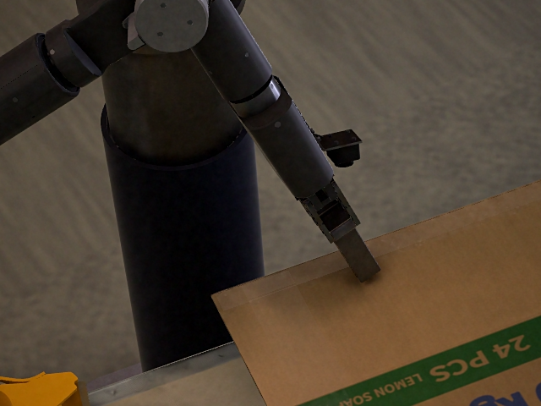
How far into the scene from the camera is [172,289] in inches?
84.72

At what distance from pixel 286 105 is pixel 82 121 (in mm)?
1803

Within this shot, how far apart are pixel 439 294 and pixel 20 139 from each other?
1739 mm

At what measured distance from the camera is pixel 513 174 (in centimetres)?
305.2

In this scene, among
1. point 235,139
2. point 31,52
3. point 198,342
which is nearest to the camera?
point 31,52

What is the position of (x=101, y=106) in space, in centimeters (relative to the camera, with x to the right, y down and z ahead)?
(-31.3, -17.7, 322.0)

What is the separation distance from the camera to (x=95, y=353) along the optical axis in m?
2.828

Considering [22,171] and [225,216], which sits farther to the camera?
[22,171]

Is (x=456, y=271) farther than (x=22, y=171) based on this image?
No

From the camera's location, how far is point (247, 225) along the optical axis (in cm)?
212.4

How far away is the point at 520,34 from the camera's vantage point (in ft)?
10.821

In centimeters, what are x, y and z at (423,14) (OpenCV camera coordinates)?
(29.3, -36.1, 335.0)

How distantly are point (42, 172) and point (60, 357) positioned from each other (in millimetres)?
424

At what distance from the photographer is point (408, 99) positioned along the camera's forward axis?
3.193 metres

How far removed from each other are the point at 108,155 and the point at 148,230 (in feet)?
0.347

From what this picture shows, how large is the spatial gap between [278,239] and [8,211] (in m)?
0.480

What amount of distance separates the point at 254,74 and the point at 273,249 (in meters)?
1.548

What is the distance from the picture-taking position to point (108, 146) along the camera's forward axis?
202.8 cm

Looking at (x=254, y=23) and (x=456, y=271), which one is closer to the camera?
(x=456, y=271)

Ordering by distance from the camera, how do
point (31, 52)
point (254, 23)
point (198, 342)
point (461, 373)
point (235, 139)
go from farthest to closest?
point (254, 23), point (198, 342), point (235, 139), point (461, 373), point (31, 52)

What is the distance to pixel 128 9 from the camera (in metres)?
1.355

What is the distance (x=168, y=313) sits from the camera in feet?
7.186

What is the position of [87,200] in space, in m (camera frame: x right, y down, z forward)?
(-0.321, -0.005, 3.061)
